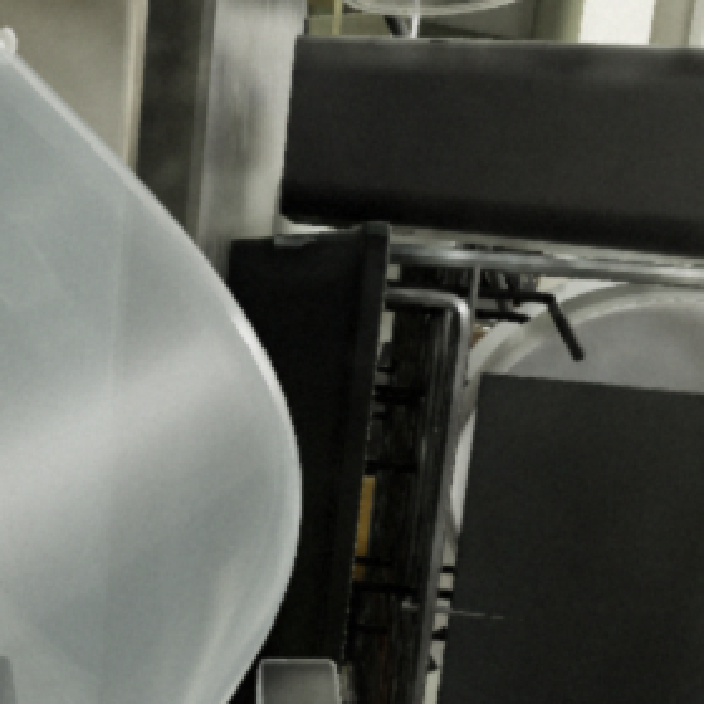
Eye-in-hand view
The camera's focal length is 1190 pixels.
What's the distance to the spot at (428, 549) from the camera position?
13.5 inches.
The spot at (697, 385) is how far from the camera?
15.8 inches.
Any idea how far the spot at (478, 380) is from the spot at (594, 230)?
2.1 inches.
distance from camera to the spot at (478, 380)?
13.8 inches.
For this image, determine the depth of the spot at (594, 230).
14.0 inches.
What's the distance from my viewpoint to the spot at (385, 84)?
13.8 inches.
How far is the spot at (330, 587) from me, looking through this camera?
13.3 inches.
depth of the spot at (566, 71)
13.8 inches.
